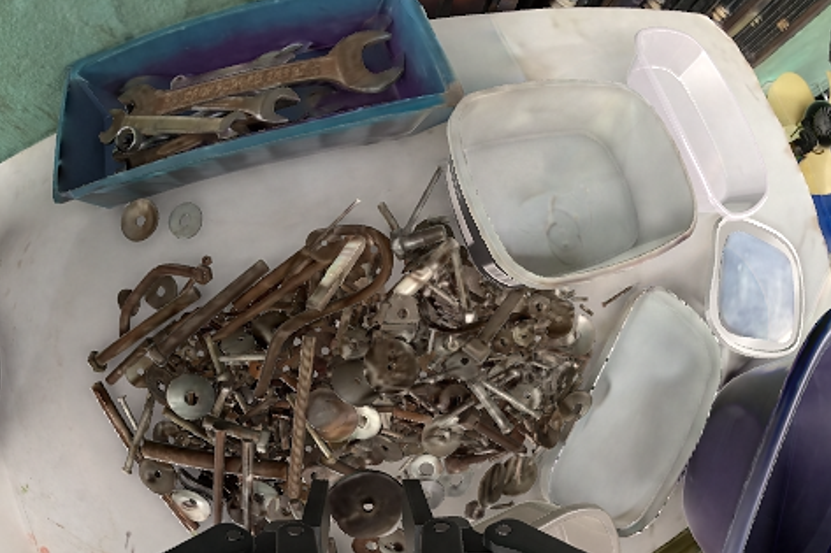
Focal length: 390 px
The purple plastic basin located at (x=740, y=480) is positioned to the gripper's right.
